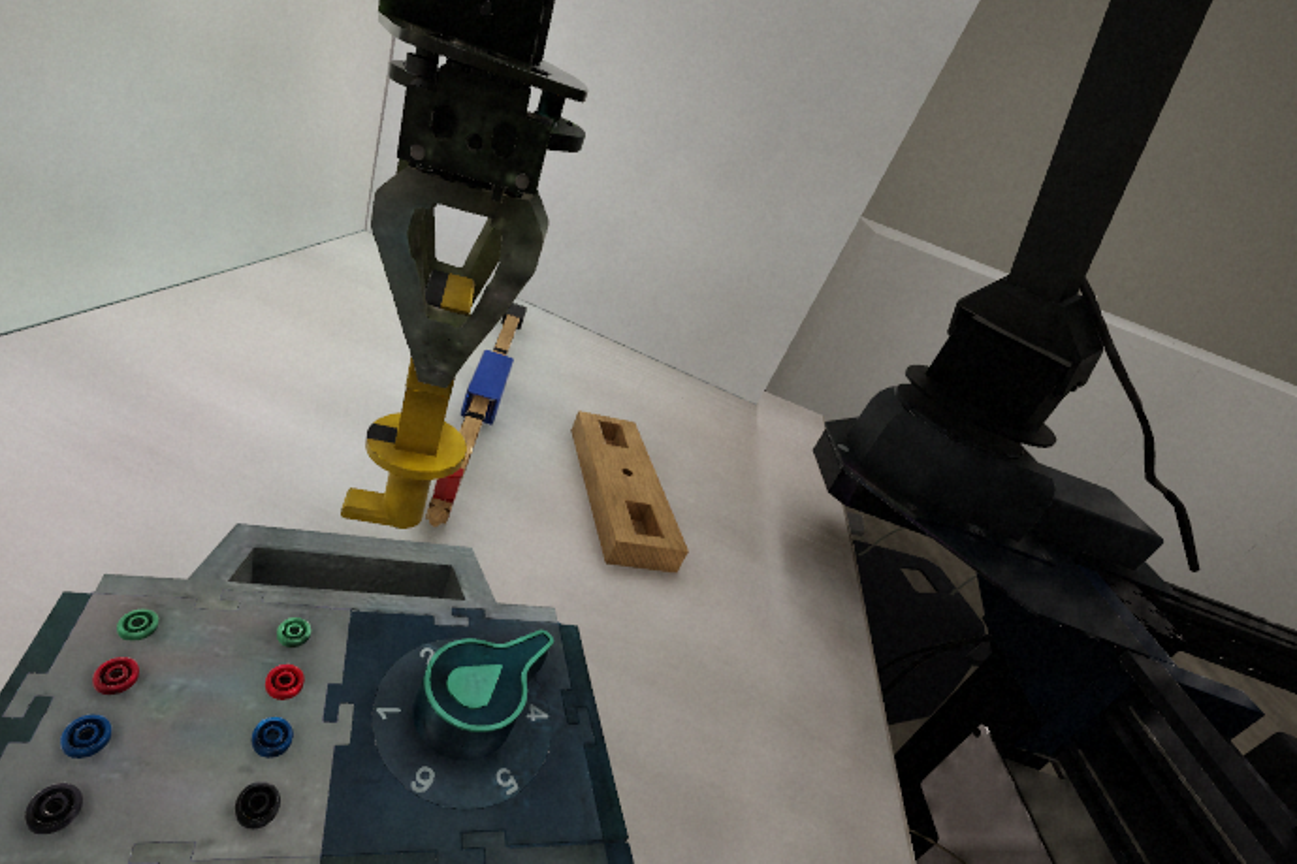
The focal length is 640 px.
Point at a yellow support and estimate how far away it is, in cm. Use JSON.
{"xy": [424, 432], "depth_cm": 27.0}
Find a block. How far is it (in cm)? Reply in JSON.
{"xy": [622, 490], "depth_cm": 55.4}
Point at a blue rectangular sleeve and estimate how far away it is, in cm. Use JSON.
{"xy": [494, 371], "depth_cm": 64.5}
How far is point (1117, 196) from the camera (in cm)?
41.1
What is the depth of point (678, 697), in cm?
42.0
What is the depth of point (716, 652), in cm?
46.5
